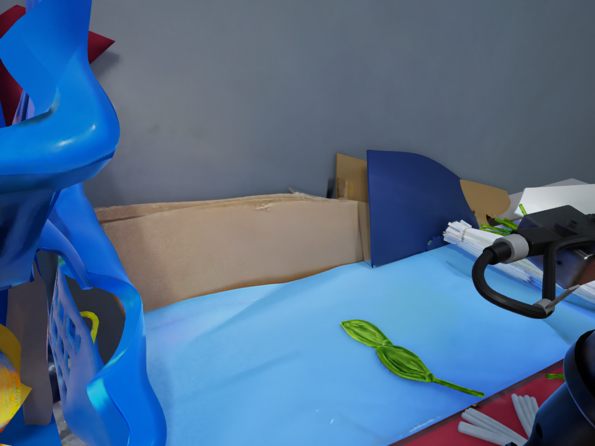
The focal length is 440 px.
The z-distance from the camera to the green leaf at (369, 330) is 24.4 inches.
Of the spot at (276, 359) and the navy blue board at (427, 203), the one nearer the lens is the spot at (276, 359).
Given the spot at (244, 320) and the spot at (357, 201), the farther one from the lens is the spot at (357, 201).
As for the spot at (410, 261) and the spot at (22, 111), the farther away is the spot at (410, 261).
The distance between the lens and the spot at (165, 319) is 23.7 inches.
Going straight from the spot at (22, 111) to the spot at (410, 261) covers 25.6 inches.
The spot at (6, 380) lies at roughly 15.3 inches from the camera.
